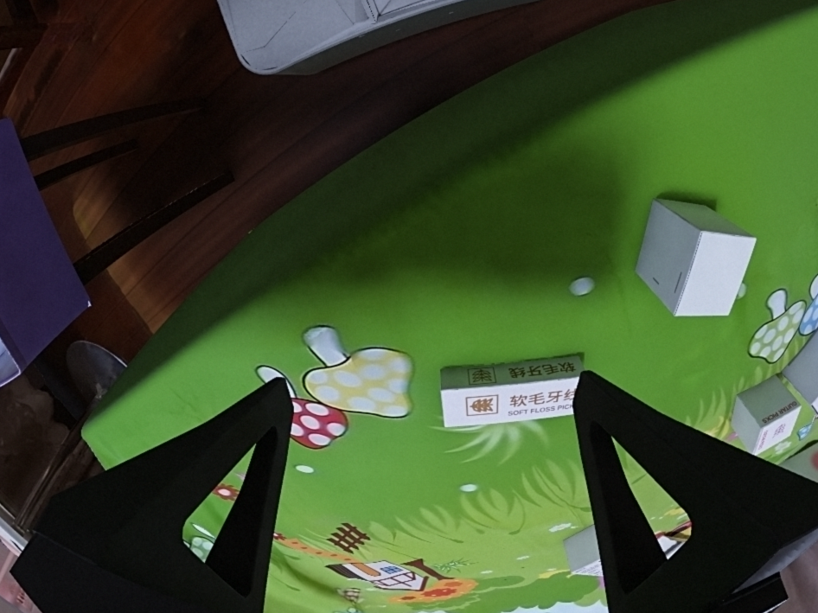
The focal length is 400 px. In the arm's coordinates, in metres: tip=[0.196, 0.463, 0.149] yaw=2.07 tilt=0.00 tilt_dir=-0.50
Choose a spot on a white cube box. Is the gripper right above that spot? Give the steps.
White cube box: pixel (710, 263)
Spot straight below the gripper: (431, 263)
Offset right in the image ≈ 0.116 m
Offset up in the image ≈ 0.021 m
Image right, in the arm's axes = (cos(yaw), sin(yaw)) = (cos(2.07), sin(2.07)) = (-0.479, 0.878)
Image up, in the arm's axes = (-sin(yaw), cos(yaw)) = (-0.878, -0.479)
Move = offset right × image right + offset up × image up = 0.116 × (-0.479, 0.878) + 0.021 × (-0.878, -0.479) = (-0.074, 0.092) m
New position = tip + move = (0.196, 0.463) + (-0.074, 0.092) = (0.122, 0.555) m
Length of the move = √((-0.074)² + 0.092²) = 0.118 m
Lined up (within 0.02 m)? 0.118 ≥ 0.02, so no
